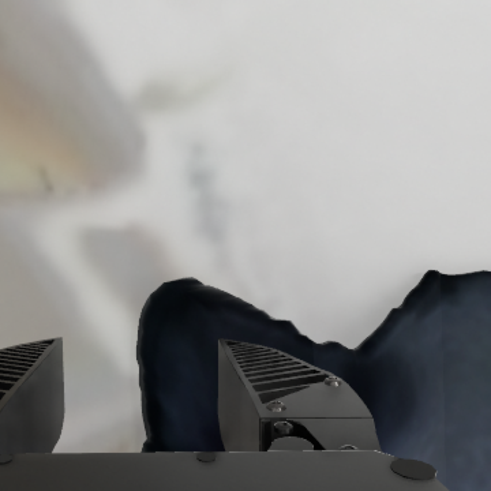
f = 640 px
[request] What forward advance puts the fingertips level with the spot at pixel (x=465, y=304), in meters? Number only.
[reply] 0.038
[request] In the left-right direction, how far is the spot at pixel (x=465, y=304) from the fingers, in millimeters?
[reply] right 113
